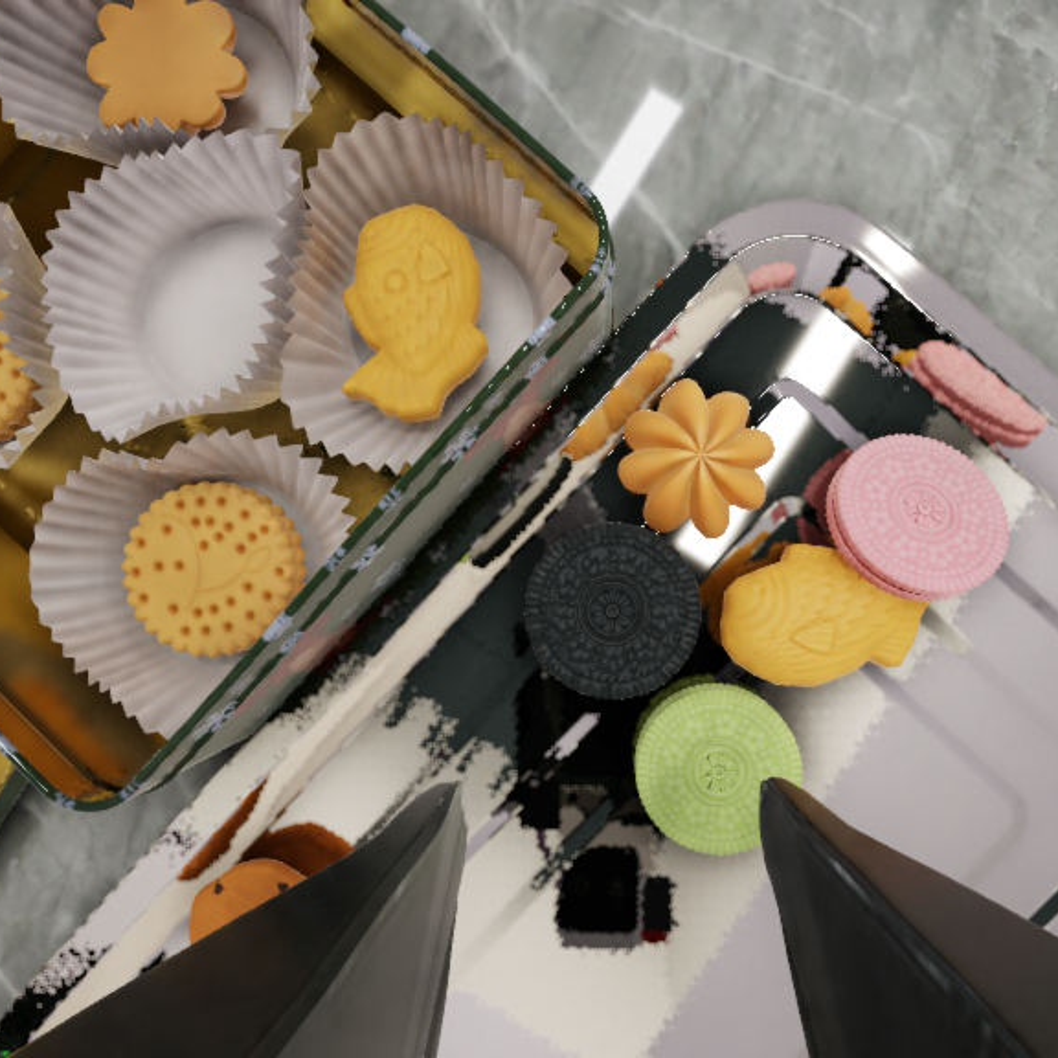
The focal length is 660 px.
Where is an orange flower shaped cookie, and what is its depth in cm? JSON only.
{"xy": [698, 443], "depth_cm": 17.0}
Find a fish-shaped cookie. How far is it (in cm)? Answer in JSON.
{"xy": [810, 610], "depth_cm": 16.3}
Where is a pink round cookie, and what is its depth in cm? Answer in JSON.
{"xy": [904, 502], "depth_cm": 16.5}
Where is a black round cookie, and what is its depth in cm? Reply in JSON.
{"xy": [643, 616], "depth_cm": 17.2}
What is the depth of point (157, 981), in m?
0.065
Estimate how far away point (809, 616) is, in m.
0.163
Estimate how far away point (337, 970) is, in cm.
6.8
